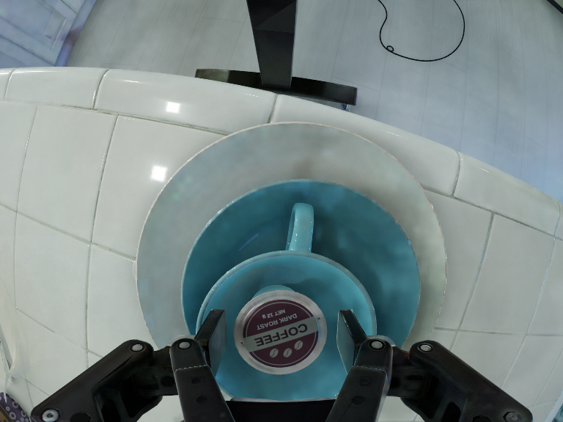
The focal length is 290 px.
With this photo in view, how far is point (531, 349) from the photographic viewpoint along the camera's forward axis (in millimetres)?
216

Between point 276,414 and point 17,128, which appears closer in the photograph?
point 276,414

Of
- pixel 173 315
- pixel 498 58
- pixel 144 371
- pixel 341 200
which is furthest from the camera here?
pixel 498 58

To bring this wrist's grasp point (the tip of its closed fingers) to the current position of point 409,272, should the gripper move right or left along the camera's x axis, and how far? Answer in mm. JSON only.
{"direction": "right", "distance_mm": 80}

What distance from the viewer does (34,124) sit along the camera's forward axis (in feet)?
0.66

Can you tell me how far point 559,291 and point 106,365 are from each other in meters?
0.41

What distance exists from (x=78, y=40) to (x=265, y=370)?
1740mm

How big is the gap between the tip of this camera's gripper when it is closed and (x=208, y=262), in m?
0.06

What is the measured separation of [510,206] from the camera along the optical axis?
0.676 ft

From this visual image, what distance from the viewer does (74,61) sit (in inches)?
42.58

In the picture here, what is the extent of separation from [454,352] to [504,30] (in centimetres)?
184.6

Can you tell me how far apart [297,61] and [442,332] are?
114.6 centimetres

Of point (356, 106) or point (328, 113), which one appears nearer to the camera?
point (328, 113)

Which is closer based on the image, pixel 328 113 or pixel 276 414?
pixel 276 414

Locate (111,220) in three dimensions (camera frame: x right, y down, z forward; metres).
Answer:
(-0.139, 0.008, 0.207)

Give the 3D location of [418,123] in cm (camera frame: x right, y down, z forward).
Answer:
(58.9, -37.7, 110.5)

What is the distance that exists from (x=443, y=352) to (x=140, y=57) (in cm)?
144.3

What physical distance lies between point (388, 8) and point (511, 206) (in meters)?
1.34

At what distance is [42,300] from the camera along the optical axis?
0.21 m

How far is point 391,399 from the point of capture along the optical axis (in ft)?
0.71

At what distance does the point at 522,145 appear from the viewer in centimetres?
110.8

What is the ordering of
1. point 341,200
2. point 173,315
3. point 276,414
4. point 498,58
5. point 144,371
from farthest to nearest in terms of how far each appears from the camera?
point 498,58 > point 173,315 > point 341,200 > point 144,371 > point 276,414

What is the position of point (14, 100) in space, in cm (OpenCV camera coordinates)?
(-29.2, -12.1, 20.1)

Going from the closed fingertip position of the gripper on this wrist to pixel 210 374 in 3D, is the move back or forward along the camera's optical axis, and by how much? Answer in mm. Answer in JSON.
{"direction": "back", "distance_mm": 74}

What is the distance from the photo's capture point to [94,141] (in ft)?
0.67

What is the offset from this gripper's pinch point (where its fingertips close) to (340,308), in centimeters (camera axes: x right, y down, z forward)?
(4.0, 0.4, 3.3)

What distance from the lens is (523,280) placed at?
0.21m
